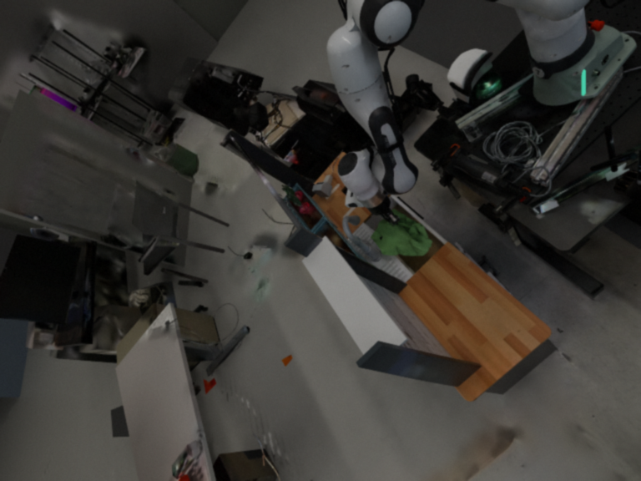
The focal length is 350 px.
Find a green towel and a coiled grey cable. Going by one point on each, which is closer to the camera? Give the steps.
Green towel: pixel (419, 241), depth ≈ 117.1 cm
Coiled grey cable: pixel (525, 138), depth ≈ 94.7 cm
Comparison: 94.7 < 117.1
Closer: coiled grey cable
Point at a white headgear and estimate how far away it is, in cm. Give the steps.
Location: (459, 74)
Opposite edges: (454, 61), (479, 78)
Size in the image = √((479 - 454)² + (78 - 61)²) = 30 px
Physical size ≈ 9.7 cm
Depth = focal length · physical size / size in the image = 350 · 9.7 / 30 = 113.2 cm
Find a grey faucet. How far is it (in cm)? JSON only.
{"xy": [365, 247], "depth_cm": 124.3}
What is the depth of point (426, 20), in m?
2.448
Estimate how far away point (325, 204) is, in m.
1.588
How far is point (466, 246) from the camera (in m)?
1.709
